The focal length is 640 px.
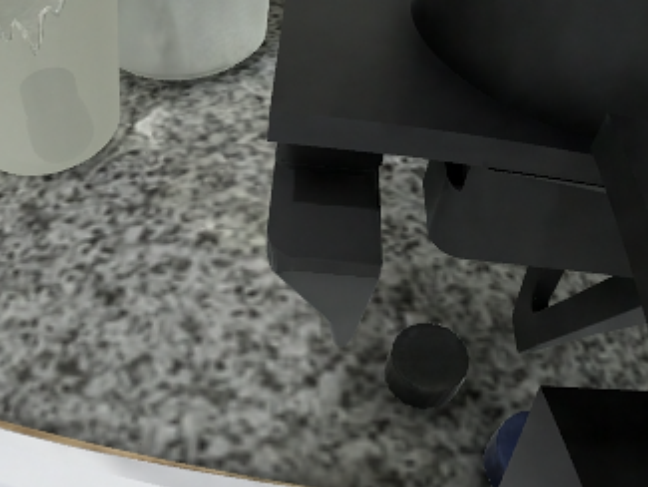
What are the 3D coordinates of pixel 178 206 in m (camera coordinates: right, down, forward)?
(-0.054, -0.014, 0.237)

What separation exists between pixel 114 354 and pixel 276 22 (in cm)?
20.9

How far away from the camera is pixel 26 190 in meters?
0.235

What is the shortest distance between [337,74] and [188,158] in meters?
0.169

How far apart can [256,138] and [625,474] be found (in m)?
0.232

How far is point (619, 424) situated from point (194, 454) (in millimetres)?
143

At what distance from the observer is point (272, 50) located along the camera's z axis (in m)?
0.312

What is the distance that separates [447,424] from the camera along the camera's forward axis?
0.191 metres

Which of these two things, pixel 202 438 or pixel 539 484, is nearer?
pixel 539 484

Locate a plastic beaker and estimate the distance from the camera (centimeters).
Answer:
(4, 16), 24.2 centimeters

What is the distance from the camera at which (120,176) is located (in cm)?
24.5

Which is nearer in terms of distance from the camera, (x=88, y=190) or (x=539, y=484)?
(x=539, y=484)

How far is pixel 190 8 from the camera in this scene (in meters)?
0.254

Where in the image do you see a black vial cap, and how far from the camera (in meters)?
(439, 366), 0.189 meters

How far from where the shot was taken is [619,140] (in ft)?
0.232

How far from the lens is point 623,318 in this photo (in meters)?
0.137

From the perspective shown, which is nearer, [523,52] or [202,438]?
[523,52]

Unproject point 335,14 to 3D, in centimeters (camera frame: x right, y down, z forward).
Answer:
(0.2, -4.0, 10.7)

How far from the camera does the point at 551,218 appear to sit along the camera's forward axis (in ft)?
0.344
